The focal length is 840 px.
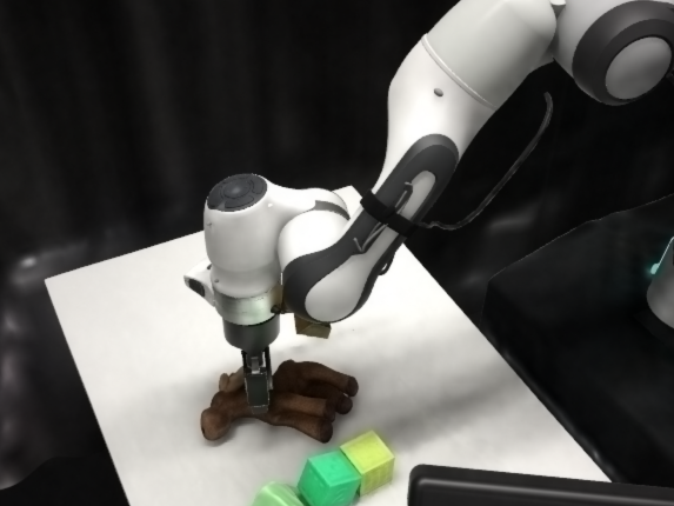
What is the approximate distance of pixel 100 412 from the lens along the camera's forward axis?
1227 millimetres

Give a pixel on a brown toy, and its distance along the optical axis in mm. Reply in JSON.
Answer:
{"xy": [299, 391], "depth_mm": 1229}

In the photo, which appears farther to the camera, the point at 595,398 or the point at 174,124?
the point at 174,124

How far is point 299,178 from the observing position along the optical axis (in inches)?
73.33

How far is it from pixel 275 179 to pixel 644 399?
37.07 inches

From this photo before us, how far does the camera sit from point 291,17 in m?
1.62

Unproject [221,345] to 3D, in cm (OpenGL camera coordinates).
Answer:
(-18.4, -14.8, -133.3)

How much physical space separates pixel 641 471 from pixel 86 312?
2.947 feet

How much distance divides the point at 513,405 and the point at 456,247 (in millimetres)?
1042

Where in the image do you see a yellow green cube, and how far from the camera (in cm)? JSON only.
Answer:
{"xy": [375, 464], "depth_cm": 109.3}

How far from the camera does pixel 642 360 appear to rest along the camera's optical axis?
1.24 m

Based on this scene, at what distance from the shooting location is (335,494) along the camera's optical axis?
106.8 centimetres

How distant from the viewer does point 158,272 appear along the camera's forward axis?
57.73 inches

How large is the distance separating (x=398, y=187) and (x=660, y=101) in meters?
1.59

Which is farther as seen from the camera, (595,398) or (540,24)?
(595,398)

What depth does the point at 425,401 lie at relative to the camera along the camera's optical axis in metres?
1.25

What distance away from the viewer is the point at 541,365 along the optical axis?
4.316ft

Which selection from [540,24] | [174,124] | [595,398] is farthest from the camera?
[174,124]

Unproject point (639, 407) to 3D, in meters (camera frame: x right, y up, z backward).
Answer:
(0.425, -0.218, -1.170)
